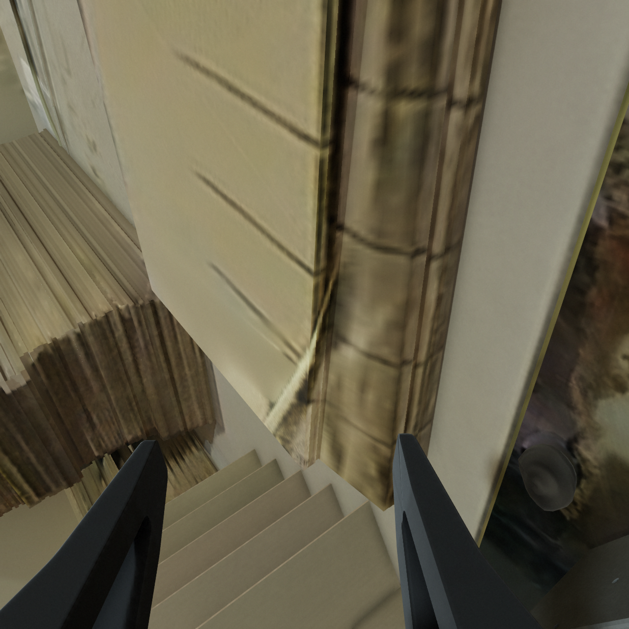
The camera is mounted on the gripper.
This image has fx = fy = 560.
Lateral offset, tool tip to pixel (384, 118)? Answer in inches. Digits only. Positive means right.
+1.1
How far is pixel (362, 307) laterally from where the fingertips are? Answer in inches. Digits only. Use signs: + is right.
+1.1
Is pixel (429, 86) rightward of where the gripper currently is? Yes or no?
yes
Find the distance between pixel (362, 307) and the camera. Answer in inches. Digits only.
8.9
